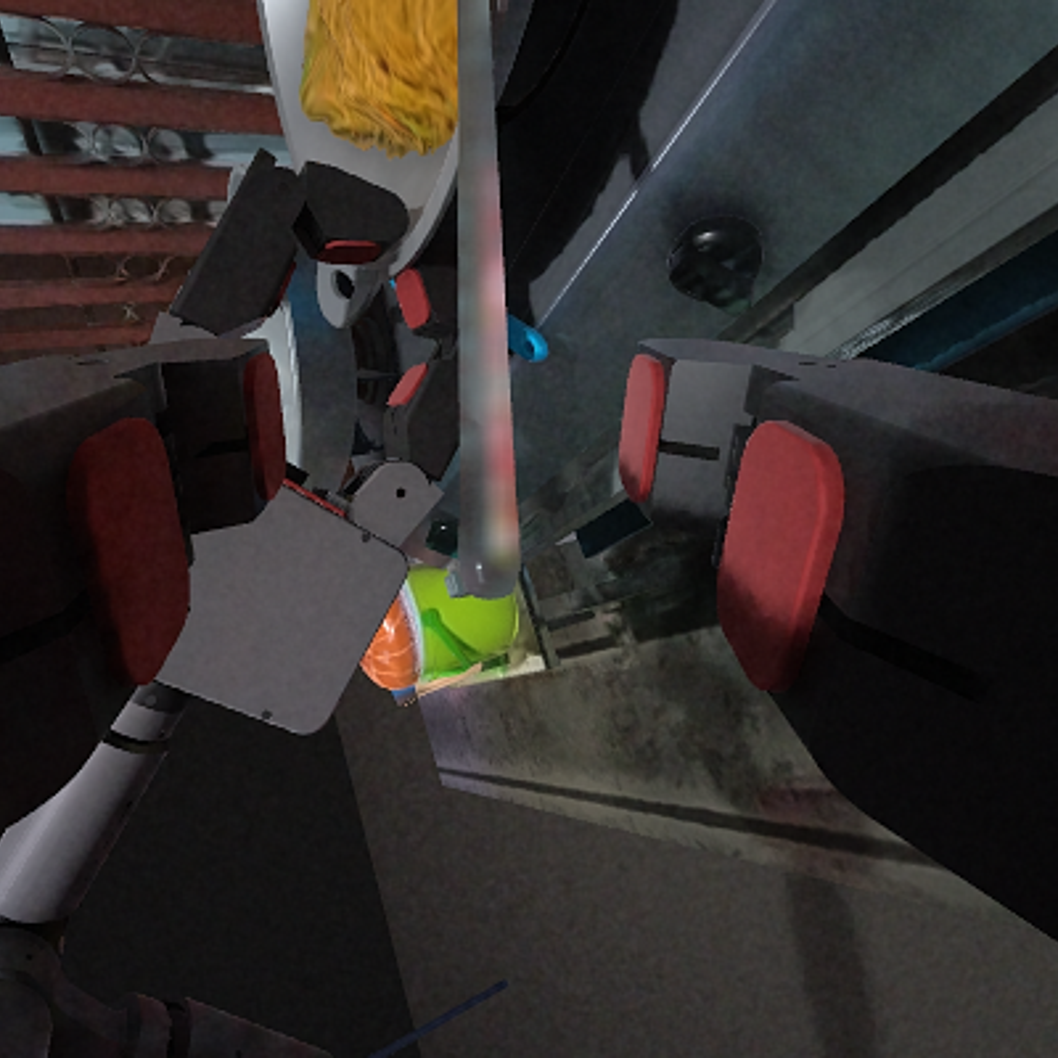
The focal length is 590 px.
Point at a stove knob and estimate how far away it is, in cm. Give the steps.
Pixel: (723, 273)
Edge pixels: (669, 250), (758, 272)
Apparent span = sqrt((758 - 669)**2 + (272 - 250)**2) = 92 px
Physical span ~ 4.5 cm
Distance from the camera = focal length * physical span / apparent span = 590 * 4.5 / 92 = 28.9 cm
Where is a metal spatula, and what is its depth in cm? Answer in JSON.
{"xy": [480, 234], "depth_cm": 16.1}
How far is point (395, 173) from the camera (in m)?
0.402
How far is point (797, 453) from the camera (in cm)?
7.2
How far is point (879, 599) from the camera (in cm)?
6.1
